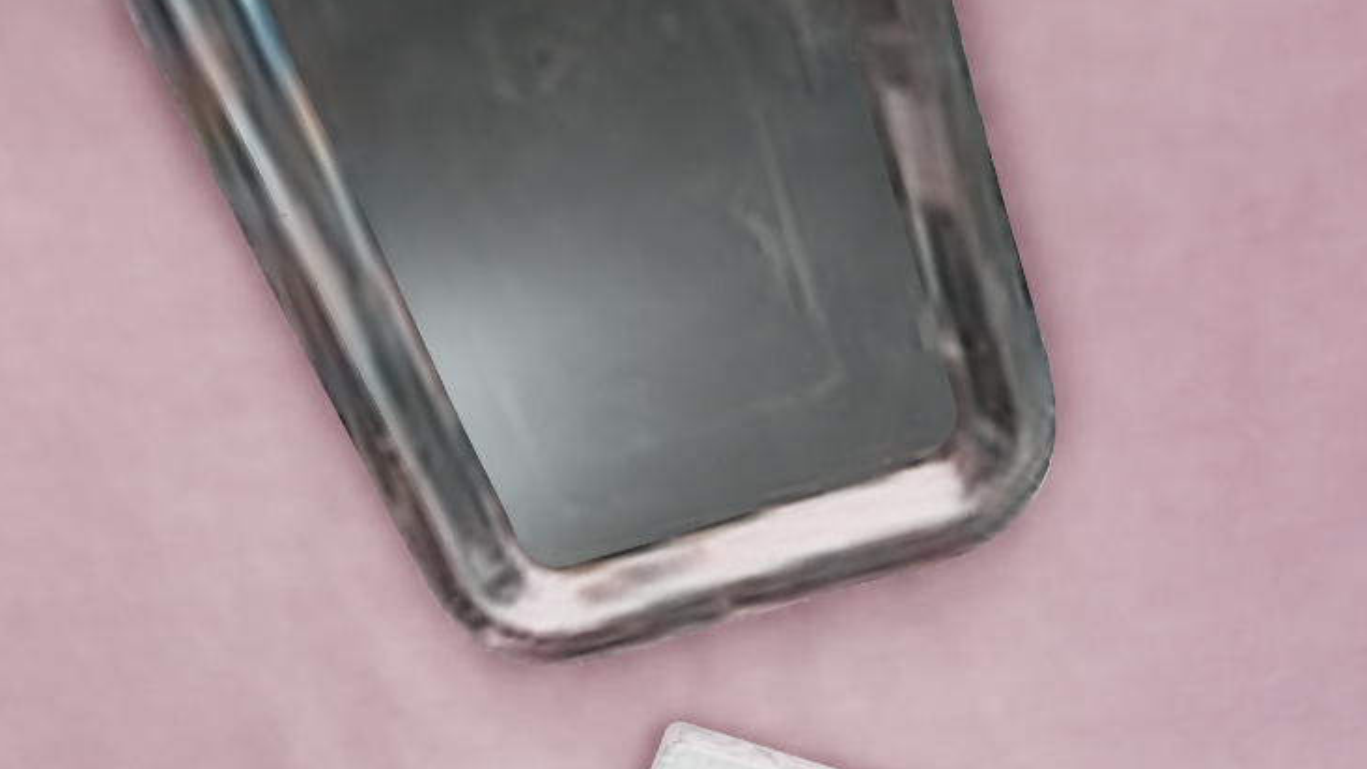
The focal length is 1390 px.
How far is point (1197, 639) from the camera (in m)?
0.435
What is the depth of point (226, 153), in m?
0.351
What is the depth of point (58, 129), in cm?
36.7
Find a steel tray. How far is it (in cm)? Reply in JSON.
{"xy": [706, 32], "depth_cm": 35.0}
